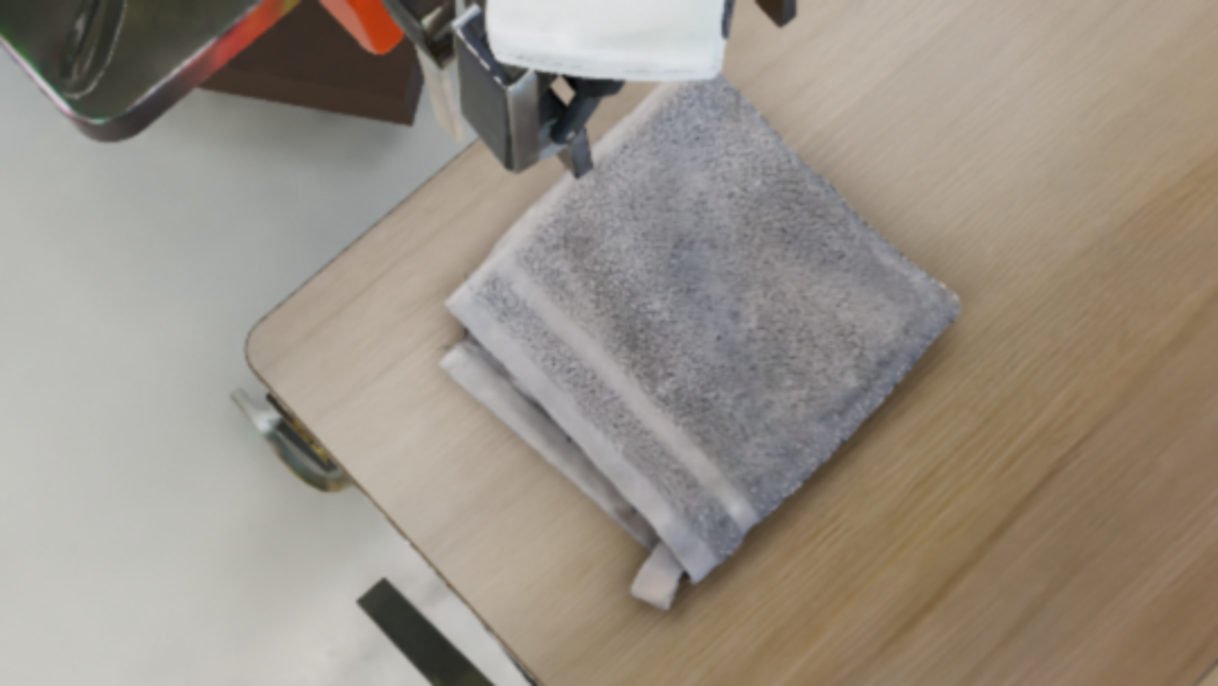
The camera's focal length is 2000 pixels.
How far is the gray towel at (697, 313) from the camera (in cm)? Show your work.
Real size ≈ 17.6 cm
Edges: (549, 462), (827, 184)
Size in the image = sqrt((827 - 549)^2 + (462 - 184)^2) = 393 px
Distance = focal length * real size / size in the image = 2000 * 17.6 / 393 = 89.6 cm
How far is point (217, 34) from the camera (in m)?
0.873
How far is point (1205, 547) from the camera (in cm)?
87.5
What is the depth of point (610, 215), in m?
0.891
